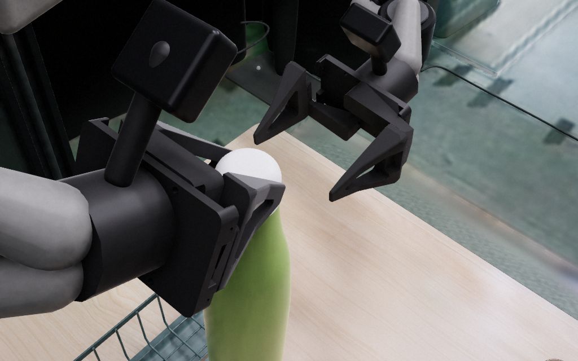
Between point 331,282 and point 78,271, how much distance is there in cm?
54.7

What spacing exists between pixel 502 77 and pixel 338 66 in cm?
178.0

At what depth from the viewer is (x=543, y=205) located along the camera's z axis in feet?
5.897

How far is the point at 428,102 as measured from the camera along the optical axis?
207.8 cm

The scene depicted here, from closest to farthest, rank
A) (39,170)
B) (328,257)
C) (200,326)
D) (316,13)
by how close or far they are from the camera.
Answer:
(200,326) → (328,257) → (39,170) → (316,13)

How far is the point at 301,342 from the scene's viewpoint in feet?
2.422

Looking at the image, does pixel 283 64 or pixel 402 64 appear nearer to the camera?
pixel 402 64

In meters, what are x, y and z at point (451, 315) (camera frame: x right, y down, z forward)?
(0.201, 0.167, 0.771)

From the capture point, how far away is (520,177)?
1.865m

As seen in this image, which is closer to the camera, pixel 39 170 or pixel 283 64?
pixel 39 170

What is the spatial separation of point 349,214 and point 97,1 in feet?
3.779

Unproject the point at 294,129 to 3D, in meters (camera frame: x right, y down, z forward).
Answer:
(0.017, -0.162, 1.967)

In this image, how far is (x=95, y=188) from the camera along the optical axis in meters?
0.280

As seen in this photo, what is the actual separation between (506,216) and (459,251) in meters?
1.004

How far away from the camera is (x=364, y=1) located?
2.115ft

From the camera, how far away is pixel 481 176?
1.862 metres

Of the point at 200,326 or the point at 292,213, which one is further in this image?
the point at 292,213

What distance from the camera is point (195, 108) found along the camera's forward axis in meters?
0.277

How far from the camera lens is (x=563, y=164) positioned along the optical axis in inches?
75.20

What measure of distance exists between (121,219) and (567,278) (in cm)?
159.2

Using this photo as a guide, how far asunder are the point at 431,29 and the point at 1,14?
0.498m

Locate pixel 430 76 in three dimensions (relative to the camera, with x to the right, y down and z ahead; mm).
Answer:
(496, -364, 2172)

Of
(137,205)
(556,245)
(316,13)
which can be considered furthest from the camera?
(316,13)
